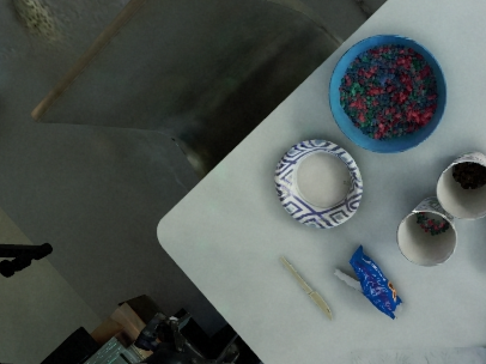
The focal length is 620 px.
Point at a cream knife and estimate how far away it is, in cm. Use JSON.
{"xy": [297, 278], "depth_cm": 112.6}
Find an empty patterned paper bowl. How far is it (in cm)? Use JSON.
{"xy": [330, 181], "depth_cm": 105.4}
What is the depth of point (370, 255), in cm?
107.2
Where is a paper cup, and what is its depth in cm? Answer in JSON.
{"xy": [437, 254], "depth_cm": 94.3}
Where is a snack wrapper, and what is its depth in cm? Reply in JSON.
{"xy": [380, 297], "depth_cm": 104.1}
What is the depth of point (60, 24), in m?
2.02
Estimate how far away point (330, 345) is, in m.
1.15
